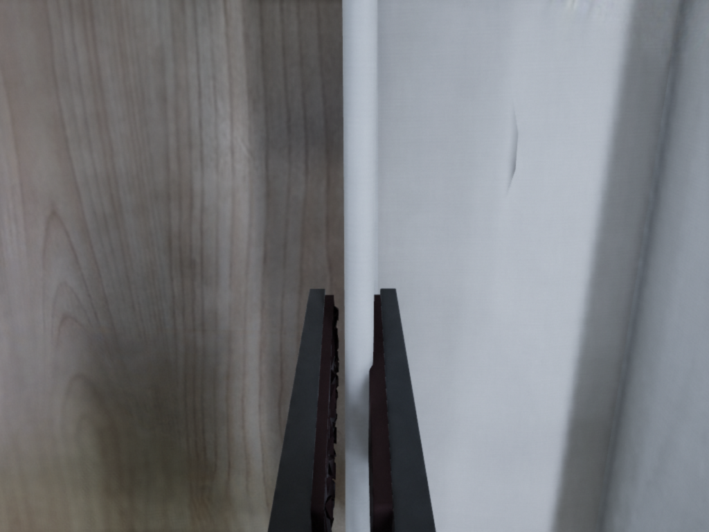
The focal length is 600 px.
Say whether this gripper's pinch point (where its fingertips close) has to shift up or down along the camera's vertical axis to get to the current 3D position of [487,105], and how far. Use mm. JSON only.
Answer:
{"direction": "up", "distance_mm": 62}

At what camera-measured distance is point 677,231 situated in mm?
182

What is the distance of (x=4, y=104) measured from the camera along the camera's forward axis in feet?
0.750

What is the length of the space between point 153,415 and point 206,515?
61mm

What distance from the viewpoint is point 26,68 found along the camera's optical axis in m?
0.224

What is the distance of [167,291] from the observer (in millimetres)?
255

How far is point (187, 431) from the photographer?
27.9 cm

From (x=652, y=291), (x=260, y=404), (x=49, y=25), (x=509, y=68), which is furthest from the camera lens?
(x=260, y=404)

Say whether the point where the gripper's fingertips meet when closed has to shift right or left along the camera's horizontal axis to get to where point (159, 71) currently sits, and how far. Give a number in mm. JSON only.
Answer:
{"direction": "left", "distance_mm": 73}

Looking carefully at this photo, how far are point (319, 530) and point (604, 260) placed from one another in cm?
14.4

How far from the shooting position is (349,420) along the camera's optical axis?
118mm

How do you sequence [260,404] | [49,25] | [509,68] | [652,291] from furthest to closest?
1. [260,404]
2. [49,25]
3. [652,291]
4. [509,68]

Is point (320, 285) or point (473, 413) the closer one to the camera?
point (473, 413)

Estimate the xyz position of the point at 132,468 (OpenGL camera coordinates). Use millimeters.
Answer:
(-106, -97, -286)

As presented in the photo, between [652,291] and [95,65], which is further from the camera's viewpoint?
[95,65]

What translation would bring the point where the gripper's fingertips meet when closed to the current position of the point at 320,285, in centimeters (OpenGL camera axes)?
(-1.4, 0.6, -11.5)

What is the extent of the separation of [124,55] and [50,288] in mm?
103

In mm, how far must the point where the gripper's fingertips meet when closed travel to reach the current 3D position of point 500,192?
77

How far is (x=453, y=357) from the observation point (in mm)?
210

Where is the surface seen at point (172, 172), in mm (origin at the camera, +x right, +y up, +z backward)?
(-72, 37, -238)

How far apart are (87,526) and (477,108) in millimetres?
271

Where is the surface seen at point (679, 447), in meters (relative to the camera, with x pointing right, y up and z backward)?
(0.098, -0.055, -0.181)

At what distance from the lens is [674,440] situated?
18.4 centimetres

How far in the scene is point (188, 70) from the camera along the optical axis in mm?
225

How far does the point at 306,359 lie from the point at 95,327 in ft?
0.584

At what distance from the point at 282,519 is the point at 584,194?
0.144 meters
